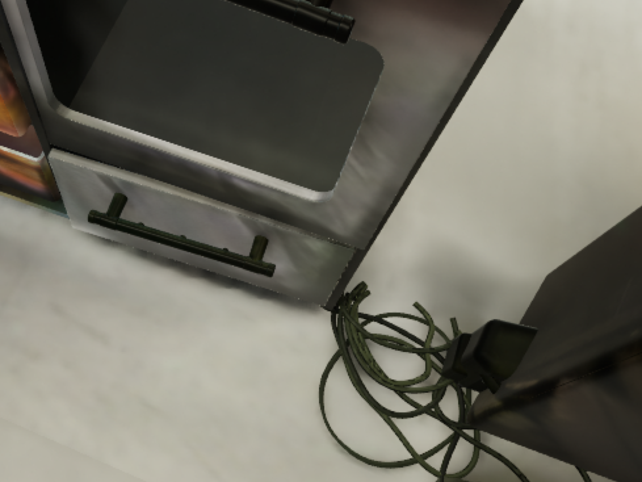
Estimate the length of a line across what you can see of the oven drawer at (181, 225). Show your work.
True size: about 32.9 cm
Edge pixels: (58, 184), (338, 278)
Apparent size = sqrt((338 - 58)^2 + (278 - 184)^2) = 295 px
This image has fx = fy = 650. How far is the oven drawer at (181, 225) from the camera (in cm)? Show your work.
Depth = focal length * true size / apparent size = 650 * 32.9 / 295 = 72.5 cm
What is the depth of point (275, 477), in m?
0.75
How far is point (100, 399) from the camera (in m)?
0.78
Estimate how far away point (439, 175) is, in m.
0.92
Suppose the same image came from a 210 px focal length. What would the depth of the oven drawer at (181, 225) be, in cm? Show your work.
Depth = focal length * true size / apparent size = 210 * 32.9 / 295 = 23.4 cm
